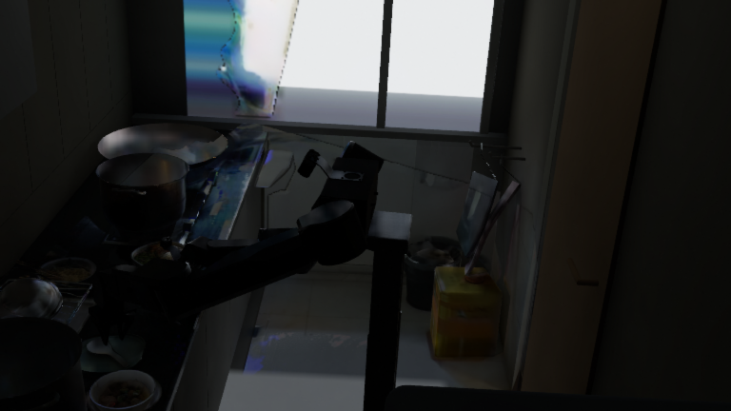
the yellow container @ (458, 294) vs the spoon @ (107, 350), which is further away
The yellow container
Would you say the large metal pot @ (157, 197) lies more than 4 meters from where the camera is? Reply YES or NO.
NO
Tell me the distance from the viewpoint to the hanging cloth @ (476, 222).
About 3.63 meters
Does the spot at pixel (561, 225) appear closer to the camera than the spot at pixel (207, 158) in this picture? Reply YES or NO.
YES
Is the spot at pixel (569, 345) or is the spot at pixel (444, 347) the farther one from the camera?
The spot at pixel (444, 347)
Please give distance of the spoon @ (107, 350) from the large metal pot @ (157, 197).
About 0.62 meters
